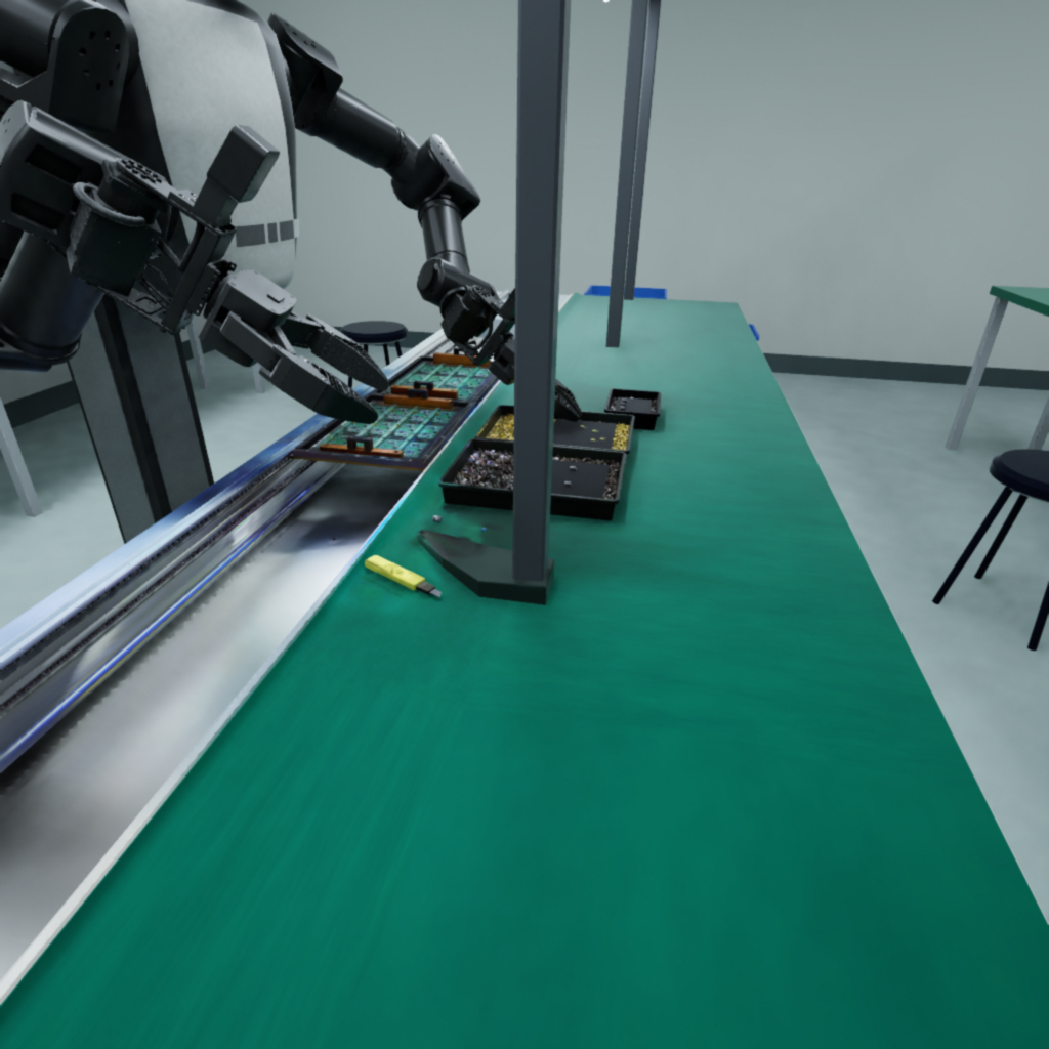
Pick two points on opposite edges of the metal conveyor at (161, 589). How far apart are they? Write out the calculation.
True size ≈ 9.6 cm
Edge pixels: (131, 556), (181, 611)
Apparent size = sqrt((181 - 131)^2 + (611 - 556)^2) = 74 px
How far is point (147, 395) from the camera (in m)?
1.020
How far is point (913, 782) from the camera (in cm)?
51.7
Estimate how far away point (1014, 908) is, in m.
0.429
